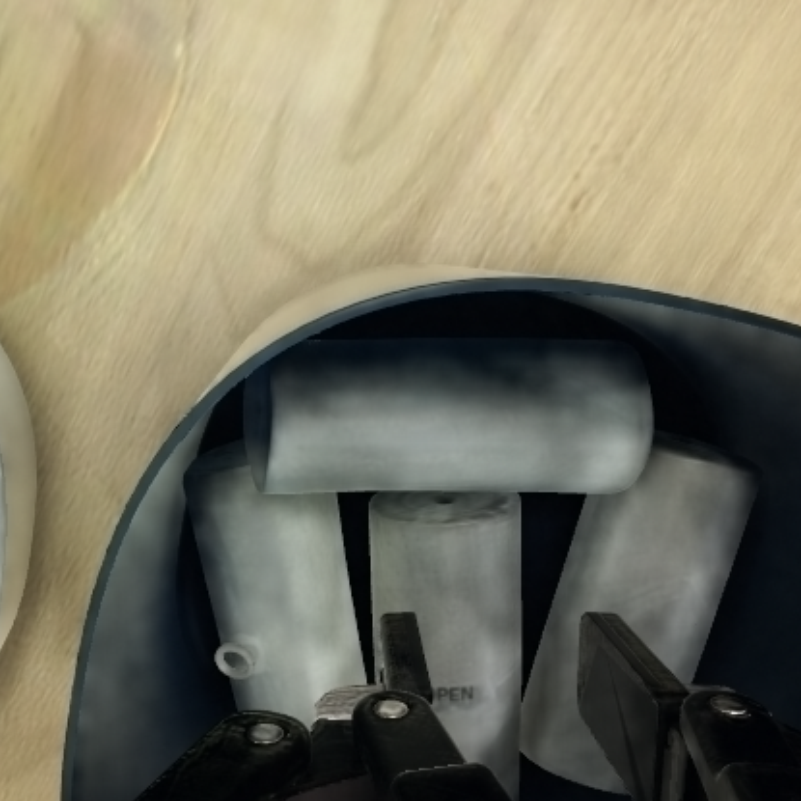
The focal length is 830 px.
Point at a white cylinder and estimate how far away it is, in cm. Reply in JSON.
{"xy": [531, 414], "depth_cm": 15.9}
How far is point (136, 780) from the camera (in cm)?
14.9
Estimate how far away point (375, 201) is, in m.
0.186
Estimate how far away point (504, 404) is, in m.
0.157
